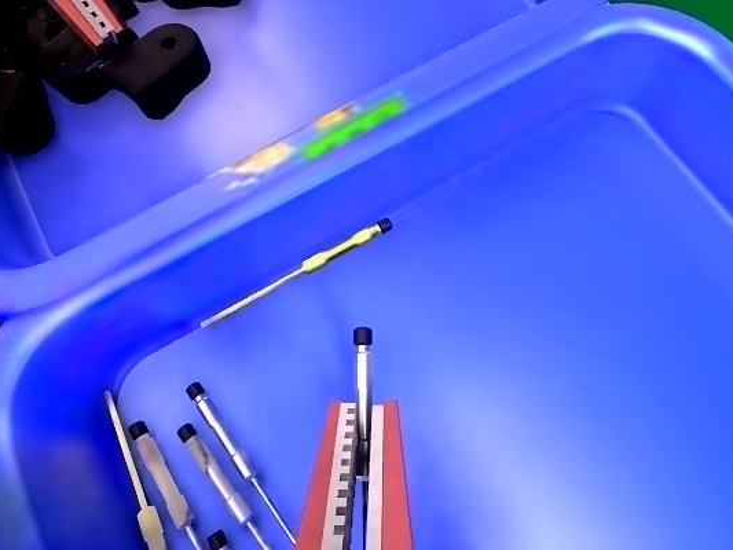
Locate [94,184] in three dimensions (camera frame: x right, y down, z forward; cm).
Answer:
(-12.5, -4.2, 20.8)

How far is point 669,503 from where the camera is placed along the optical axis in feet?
0.505

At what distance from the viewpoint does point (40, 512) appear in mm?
138

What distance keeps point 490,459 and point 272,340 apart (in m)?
0.097

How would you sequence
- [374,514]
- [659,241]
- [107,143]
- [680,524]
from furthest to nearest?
[107,143]
[659,241]
[680,524]
[374,514]

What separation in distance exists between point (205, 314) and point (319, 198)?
0.069 m

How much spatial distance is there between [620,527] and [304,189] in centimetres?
16.8

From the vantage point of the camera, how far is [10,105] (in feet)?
0.633

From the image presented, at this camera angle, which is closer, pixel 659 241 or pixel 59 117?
pixel 659 241

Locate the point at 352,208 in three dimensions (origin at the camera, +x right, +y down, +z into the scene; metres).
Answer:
(-0.005, -0.027, 0.180)

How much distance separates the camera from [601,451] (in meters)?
0.161

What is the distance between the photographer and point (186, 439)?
168mm

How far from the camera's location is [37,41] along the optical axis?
0.701 feet

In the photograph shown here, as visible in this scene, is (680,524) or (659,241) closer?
(680,524)

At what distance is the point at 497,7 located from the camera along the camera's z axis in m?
0.224

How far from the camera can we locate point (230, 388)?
0.178 metres

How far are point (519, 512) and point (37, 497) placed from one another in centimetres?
15.9
